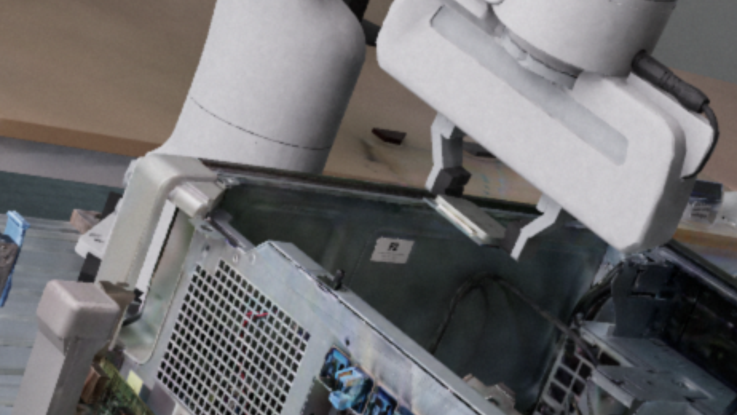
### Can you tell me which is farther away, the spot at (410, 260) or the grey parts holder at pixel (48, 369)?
The spot at (410, 260).

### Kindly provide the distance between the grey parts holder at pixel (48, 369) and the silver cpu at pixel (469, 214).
247 millimetres.

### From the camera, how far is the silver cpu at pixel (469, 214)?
1016 millimetres.

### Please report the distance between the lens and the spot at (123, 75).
2258 millimetres.

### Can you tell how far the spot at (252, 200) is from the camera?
1134 millimetres.

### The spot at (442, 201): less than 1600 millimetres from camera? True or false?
True.

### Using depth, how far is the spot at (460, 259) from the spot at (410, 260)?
44 millimetres.

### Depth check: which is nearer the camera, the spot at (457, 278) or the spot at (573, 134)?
The spot at (573, 134).

